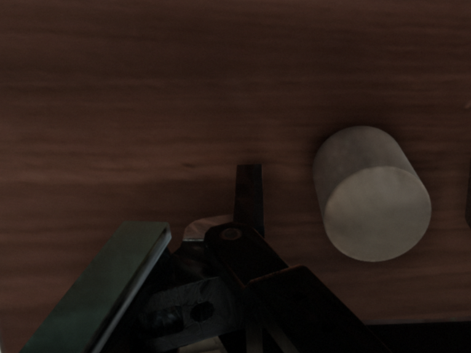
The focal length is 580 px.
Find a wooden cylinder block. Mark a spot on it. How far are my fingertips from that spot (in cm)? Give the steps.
Where the fingertips would meet: at (362, 183), depth ~ 17.3 cm
Wooden cylinder block: at (380, 211), depth ~ 15.1 cm
Forward = object depth - fingertip depth = 15.1 - 17.3 = -2.2 cm
Right of the fingertips ~ 0.1 cm
Down from the fingertips ~ 0.6 cm
Straight-line distance = sqrt(forward**2 + right**2 + down**2) = sqrt((-2.2)**2 + 0.1**2 + 0.6**2) = 2.3 cm
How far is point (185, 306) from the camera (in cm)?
11.8
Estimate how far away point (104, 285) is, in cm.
10.1
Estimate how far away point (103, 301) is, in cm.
9.7
